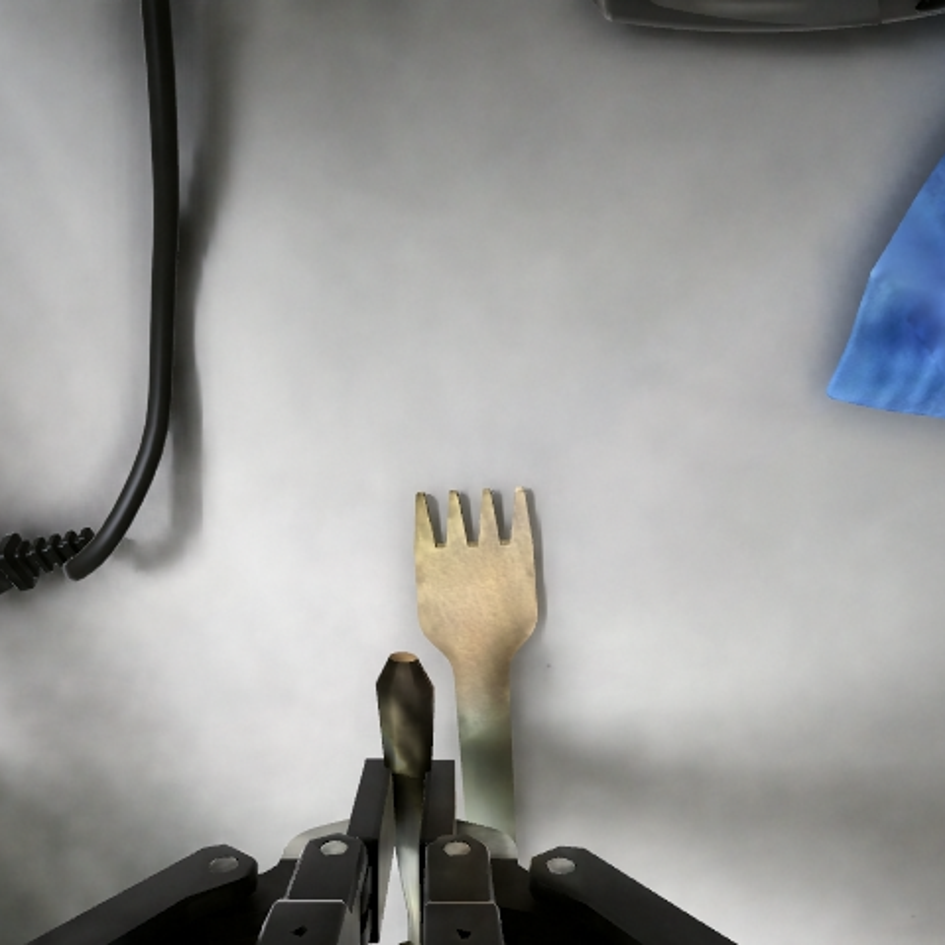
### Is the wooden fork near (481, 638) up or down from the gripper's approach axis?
Up.

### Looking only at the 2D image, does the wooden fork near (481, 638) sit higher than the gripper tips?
Yes.

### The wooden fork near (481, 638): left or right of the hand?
Right.

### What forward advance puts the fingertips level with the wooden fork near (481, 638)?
1.5 centimetres.

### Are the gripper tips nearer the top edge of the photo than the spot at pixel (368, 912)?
Yes.

